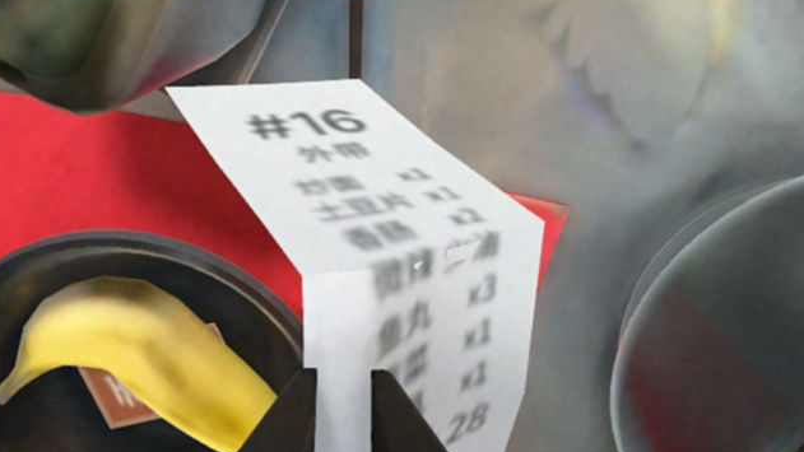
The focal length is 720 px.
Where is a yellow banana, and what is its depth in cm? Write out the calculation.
Location: (196, 400)
Endpoints: (23, 331), (269, 387)
Size in the image = √((269 − 23)² + (387 − 331)²) = 252 px
True size ≈ 12.8 cm
Depth = focal length × true size ÷ size in the image = 720 × 12.8 ÷ 252 = 36.6 cm
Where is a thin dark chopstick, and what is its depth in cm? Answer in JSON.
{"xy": [352, 1], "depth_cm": 31.8}
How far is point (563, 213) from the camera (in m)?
0.347
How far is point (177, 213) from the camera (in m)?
0.362
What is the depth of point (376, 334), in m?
0.116
